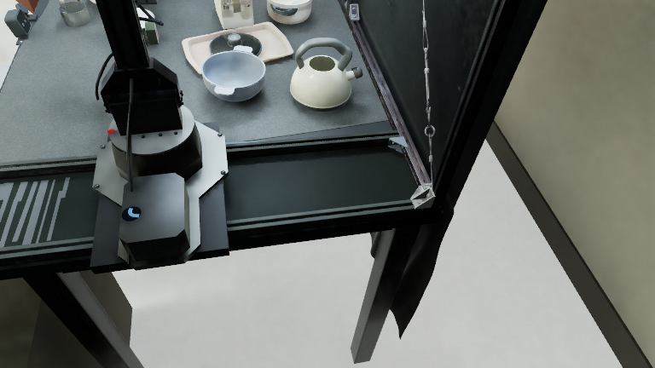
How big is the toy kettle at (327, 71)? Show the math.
Physical size ~ 14.0 cm
Edge pixels: (321, 111), (333, 38)
Size in the image = sqrt((333 - 321)**2 + (111 - 38)**2) = 74 px
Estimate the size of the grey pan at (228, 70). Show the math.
Physical size ~ 12.5 cm
Edge pixels: (206, 86), (264, 64)
Size in the image = sqrt((264 - 206)**2 + (86 - 64)**2) = 62 px
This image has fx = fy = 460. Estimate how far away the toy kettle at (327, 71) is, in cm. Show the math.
Depth = focal length * physical size / size in the image = 460 * 14.0 / 74 = 87.0 cm
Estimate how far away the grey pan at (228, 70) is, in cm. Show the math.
Depth = focal length * physical size / size in the image = 460 * 12.5 / 62 = 92.7 cm
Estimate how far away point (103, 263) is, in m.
0.62
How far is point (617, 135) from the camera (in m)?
1.32
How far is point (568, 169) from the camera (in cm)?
154.1
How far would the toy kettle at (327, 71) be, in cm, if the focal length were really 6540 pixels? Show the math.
Depth = focal length * physical size / size in the image = 6540 * 14.0 / 74 = 1237.3 cm
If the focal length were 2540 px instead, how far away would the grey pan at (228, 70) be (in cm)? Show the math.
Depth = focal length * physical size / size in the image = 2540 * 12.5 / 62 = 512.1 cm
